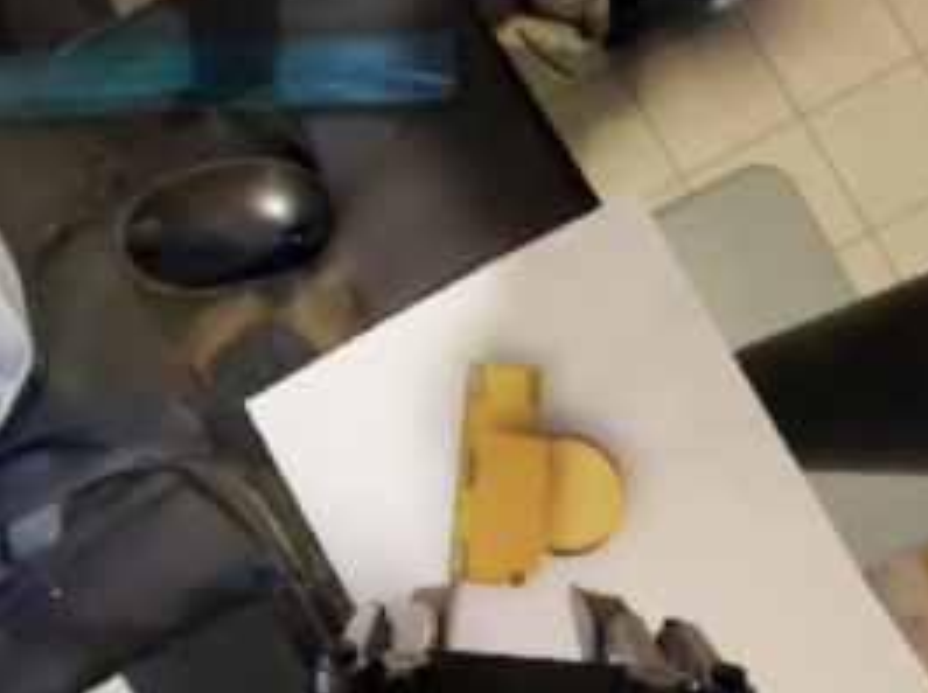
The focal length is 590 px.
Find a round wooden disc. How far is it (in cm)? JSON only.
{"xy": [583, 498], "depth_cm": 26.7}
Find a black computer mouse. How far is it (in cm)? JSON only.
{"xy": [274, 208], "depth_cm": 26.2}
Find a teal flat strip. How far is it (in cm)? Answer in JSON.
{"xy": [320, 61], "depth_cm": 29.1}
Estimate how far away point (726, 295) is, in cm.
79.6
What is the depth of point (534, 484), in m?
0.262
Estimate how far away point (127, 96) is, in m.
0.293
